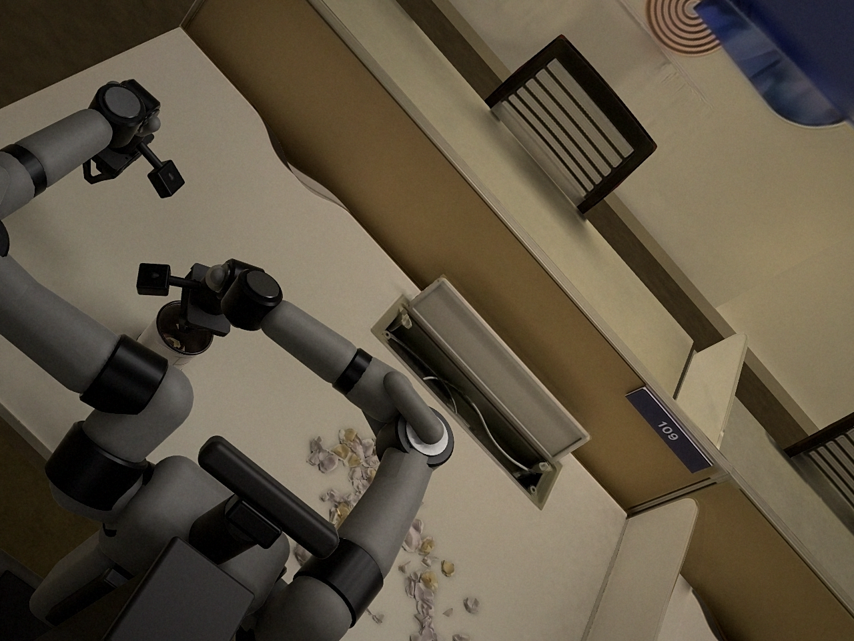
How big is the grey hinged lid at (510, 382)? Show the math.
Actual size ≈ 46.1 cm
Opposite edges: (424, 289), (573, 450)
Size in the image = sqrt((573 - 424)^2 + (450 - 289)^2) = 219 px
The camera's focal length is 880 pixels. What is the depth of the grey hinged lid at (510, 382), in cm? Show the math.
Depth = focal length * actual size / size in the image = 880 * 46.1 / 219 = 185.2 cm
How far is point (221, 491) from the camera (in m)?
1.053
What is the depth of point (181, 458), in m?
1.047
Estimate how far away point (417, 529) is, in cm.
155.8
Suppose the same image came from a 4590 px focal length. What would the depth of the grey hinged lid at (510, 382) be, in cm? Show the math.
Depth = focal length * actual size / size in the image = 4590 * 46.1 / 219 = 966.2 cm
